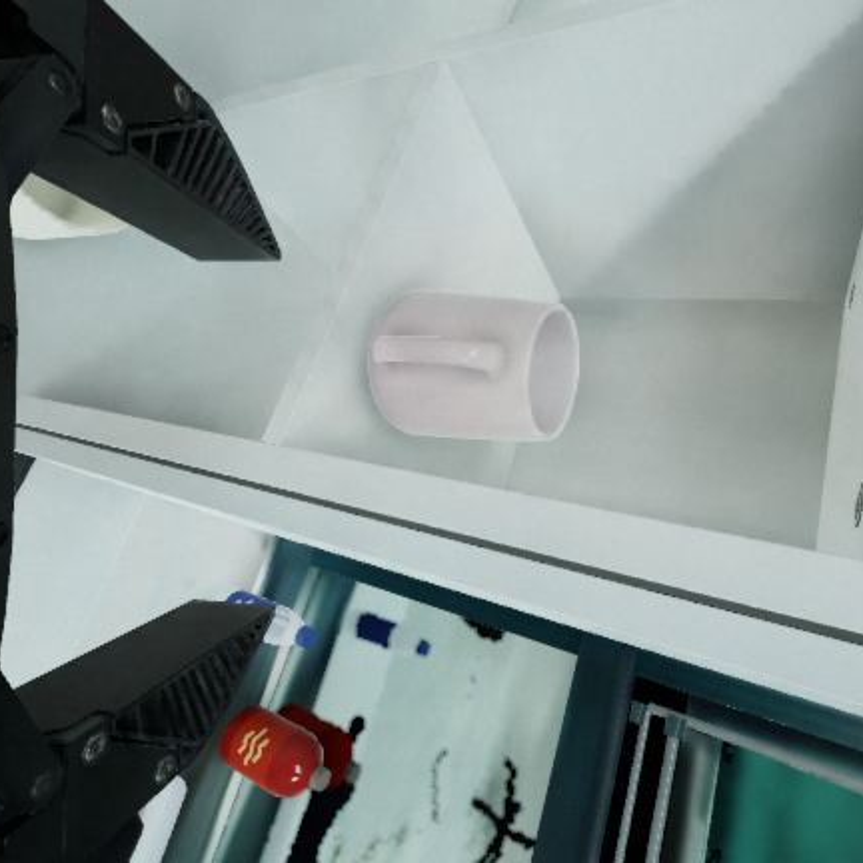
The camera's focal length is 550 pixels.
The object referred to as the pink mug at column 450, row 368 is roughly twelve centimetres long.
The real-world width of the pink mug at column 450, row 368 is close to eight centimetres.
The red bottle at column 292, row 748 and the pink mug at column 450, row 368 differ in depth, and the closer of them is the pink mug.
